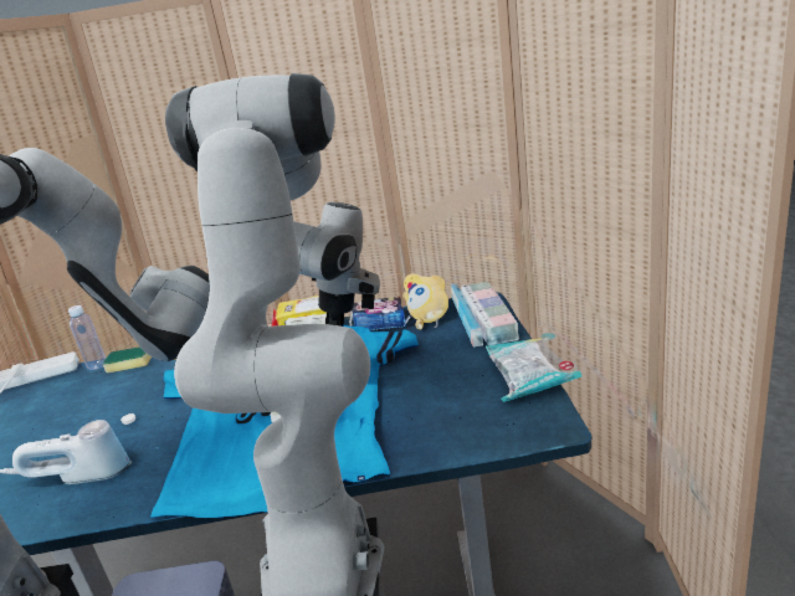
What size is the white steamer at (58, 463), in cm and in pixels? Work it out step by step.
Real size ~ 18.8 cm
Opposite edges: (23, 475), (120, 443)
Size in pixels = sqrt((120 - 23)**2 + (475 - 443)**2) = 102 px
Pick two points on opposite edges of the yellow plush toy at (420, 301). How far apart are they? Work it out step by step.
Real size ~ 10.8 cm
Opposite edges: (406, 301), (448, 301)
Size in pixels = 448 - 406 = 42 px
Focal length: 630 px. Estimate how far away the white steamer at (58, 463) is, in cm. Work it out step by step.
Distance from the camera = focal length * real size / size in pixels = 630 * 18.8 / 102 = 116.1 cm
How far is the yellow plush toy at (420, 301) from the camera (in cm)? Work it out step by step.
Distance from the camera = focal length * real size / size in pixels = 630 * 10.8 / 42 = 162.0 cm
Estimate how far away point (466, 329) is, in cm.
155.9
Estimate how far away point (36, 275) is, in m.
2.057
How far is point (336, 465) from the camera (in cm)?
86.7
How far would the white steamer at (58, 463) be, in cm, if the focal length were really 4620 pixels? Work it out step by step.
Distance from the camera = focal length * real size / size in pixels = 4620 * 18.8 / 102 = 851.5 cm
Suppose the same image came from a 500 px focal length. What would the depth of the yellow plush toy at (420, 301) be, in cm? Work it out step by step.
Distance from the camera = focal length * real size / size in pixels = 500 * 10.8 / 42 = 128.6 cm
